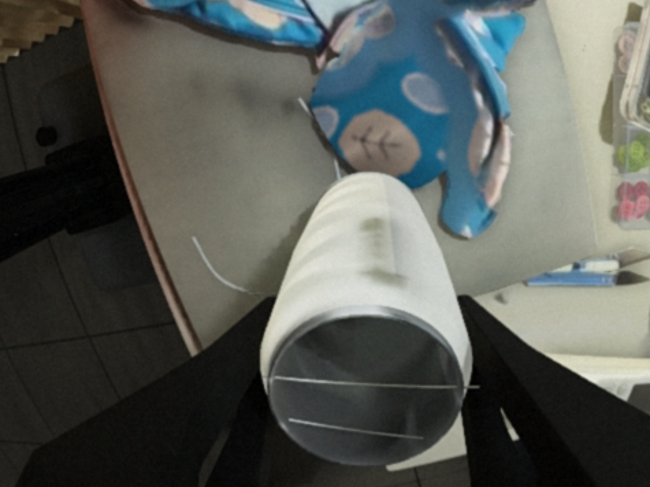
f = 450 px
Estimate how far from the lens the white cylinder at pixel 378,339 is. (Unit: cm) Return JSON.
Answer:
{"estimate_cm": 14.7}
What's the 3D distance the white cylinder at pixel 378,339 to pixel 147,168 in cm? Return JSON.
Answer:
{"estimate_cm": 17.1}
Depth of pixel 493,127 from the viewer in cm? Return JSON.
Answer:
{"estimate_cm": 21.3}
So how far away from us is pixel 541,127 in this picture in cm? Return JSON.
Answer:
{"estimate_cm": 22.1}
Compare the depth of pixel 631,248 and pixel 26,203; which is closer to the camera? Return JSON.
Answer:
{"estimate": "pixel 631,248"}
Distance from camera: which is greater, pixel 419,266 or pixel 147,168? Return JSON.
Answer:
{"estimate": "pixel 147,168"}
